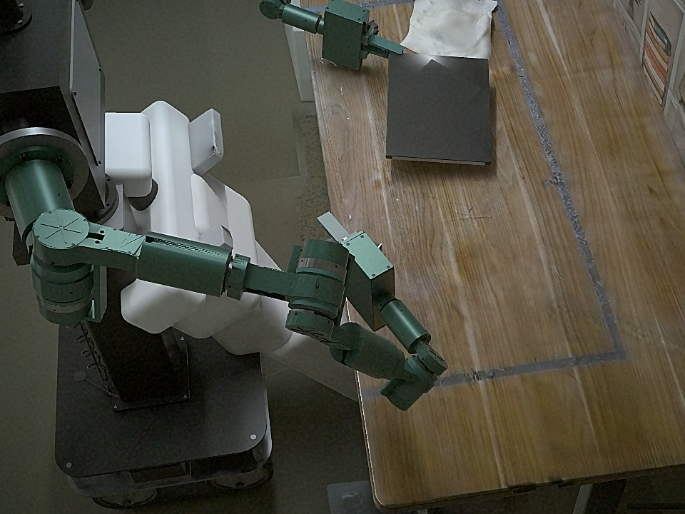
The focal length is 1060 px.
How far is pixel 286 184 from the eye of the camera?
3.35 meters

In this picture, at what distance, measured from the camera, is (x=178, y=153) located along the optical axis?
226.7 cm

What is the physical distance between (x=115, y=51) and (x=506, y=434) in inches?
96.12

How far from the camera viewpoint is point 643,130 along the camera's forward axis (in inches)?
88.10

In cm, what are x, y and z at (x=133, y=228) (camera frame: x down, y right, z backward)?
(-5.5, -41.1, -211.1)

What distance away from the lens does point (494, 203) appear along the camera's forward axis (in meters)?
2.14

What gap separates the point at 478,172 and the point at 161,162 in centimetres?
65.7

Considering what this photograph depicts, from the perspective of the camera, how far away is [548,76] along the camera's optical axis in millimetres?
2352

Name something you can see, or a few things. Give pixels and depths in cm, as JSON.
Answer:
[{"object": "rectangular panel", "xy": [418, 116], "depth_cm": 220.6}]

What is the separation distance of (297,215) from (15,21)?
66.66 inches

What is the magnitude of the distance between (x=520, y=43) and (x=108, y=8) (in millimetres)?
1992

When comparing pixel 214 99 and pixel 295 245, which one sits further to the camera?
pixel 214 99

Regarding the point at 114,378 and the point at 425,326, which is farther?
the point at 114,378

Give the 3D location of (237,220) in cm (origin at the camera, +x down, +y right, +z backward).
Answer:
(-8.0, -23.1, -236.6)

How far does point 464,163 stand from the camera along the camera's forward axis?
216.0 cm

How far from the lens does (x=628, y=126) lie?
2.25 meters

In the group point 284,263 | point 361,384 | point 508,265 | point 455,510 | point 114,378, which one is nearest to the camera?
point 361,384

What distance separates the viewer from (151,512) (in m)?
2.71
